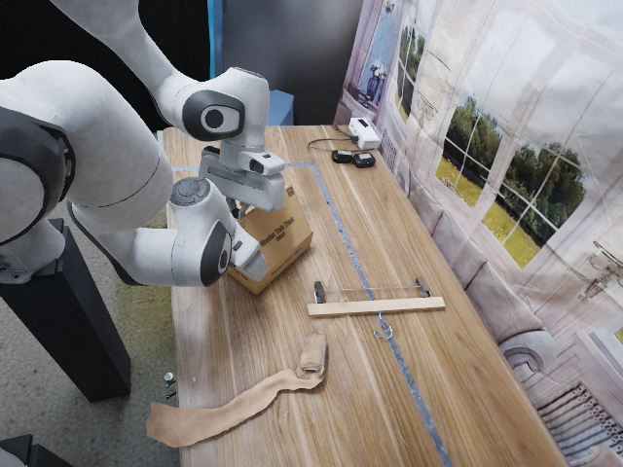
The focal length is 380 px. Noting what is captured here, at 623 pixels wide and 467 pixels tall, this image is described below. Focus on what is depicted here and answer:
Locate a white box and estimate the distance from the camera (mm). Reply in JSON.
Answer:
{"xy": [364, 134], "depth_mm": 1352}

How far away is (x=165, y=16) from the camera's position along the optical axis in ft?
6.618

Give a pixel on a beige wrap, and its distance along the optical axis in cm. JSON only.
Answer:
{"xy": [187, 432], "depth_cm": 68.4}

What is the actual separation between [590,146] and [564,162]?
2.32 inches

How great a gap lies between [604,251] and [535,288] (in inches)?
7.01

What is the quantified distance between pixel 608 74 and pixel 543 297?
1.472 ft

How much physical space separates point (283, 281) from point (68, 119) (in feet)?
2.226

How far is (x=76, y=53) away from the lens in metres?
2.036

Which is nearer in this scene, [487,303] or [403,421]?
[403,421]

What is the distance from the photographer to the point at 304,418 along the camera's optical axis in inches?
29.07

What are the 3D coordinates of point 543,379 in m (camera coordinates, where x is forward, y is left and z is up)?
(0.833, -0.511, -0.323)

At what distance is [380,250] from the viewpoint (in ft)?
3.474

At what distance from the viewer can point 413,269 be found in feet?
3.388

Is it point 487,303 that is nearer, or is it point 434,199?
point 487,303

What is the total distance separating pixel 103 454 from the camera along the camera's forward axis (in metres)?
1.337

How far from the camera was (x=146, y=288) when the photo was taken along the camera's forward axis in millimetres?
1784

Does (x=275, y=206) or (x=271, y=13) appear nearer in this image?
(x=275, y=206)

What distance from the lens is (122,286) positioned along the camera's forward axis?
5.804 feet

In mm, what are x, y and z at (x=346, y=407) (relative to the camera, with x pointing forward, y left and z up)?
(766, -70, -352)

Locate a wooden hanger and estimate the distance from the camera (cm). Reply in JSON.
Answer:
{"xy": [360, 306], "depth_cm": 91.0}
